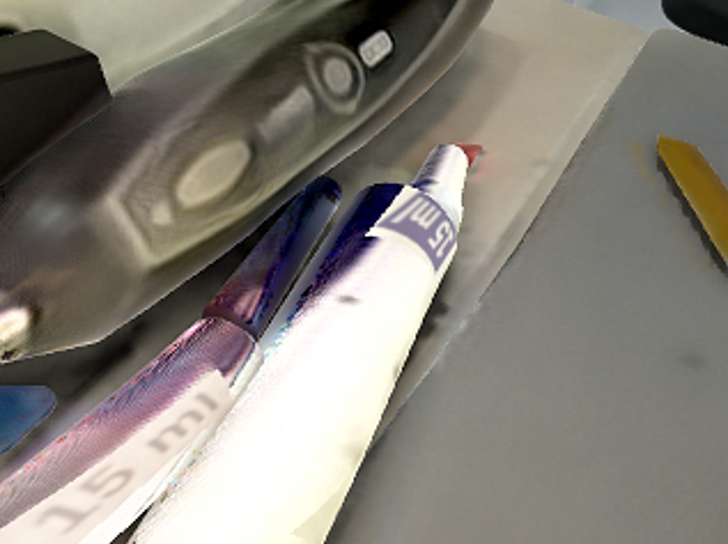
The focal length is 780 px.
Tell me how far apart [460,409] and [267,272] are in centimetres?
3.6

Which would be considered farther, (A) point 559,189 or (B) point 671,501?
(A) point 559,189

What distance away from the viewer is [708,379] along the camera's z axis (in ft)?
0.426

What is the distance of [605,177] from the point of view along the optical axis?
16.5 cm

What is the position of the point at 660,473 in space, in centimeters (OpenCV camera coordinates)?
(4.2, 2.9, 11.5)

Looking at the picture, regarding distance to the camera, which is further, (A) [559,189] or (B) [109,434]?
(A) [559,189]

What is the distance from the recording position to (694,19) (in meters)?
1.204

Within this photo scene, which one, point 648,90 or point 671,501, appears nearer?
point 671,501

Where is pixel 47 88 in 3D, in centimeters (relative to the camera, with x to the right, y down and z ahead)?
(-4.1, -2.4, 9.9)

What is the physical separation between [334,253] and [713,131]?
107 millimetres

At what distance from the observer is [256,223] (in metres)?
0.125

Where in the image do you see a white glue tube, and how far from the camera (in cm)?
[354,338], 10.9 cm

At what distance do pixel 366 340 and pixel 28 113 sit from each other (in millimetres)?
54

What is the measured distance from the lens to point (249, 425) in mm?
101

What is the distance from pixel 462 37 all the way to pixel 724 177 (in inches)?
2.42

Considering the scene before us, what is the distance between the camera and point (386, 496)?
10.5 centimetres

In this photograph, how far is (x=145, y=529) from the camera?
0.093m

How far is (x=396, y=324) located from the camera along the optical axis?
11.3cm
